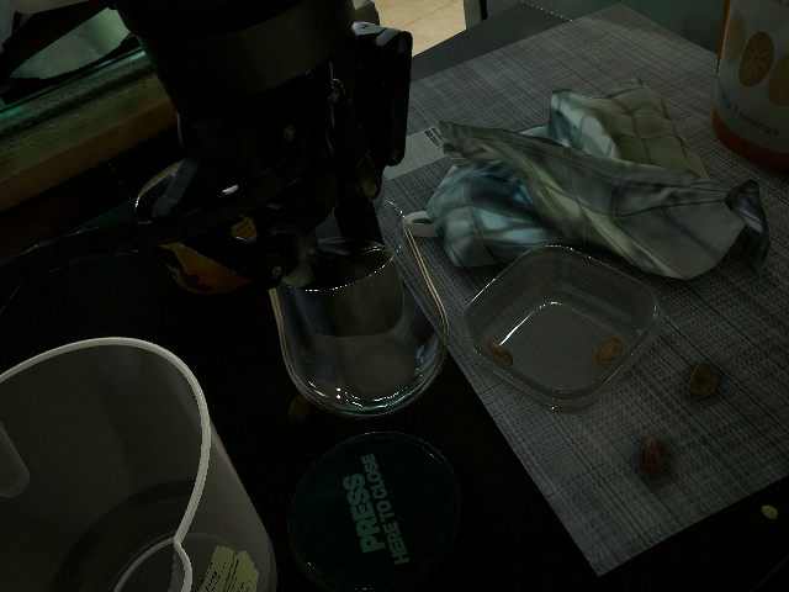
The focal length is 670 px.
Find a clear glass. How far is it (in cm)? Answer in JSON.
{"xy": [381, 322], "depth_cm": 30.8}
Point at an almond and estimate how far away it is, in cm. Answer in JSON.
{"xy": [649, 452], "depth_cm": 32.2}
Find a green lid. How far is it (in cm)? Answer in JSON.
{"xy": [338, 512], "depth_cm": 33.4}
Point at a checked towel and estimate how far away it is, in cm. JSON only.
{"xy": [589, 144], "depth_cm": 44.1}
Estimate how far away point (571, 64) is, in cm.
58.6
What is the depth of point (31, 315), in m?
0.493
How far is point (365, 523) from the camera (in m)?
0.327
